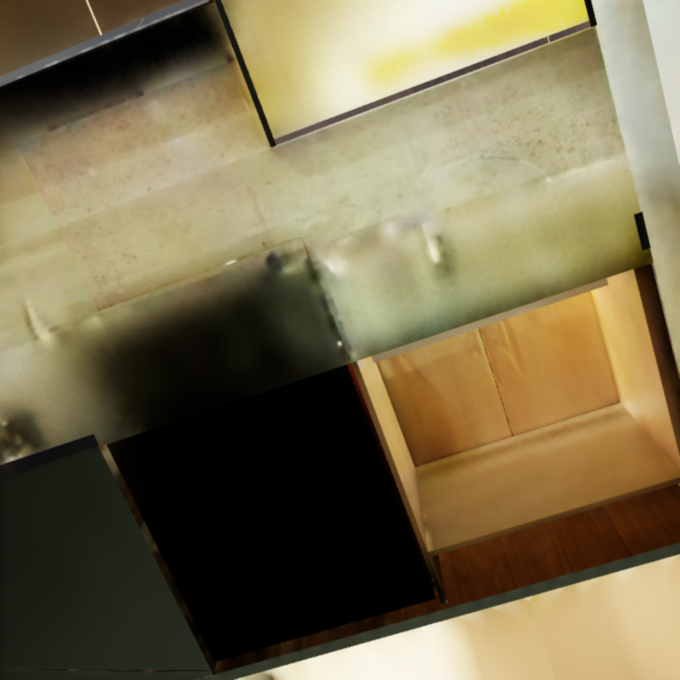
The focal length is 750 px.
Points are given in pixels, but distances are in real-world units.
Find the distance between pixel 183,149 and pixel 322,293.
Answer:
roughly 0.52 m
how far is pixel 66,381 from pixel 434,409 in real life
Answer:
Somewhere around 1.29 m.
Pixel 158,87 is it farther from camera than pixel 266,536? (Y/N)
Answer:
N
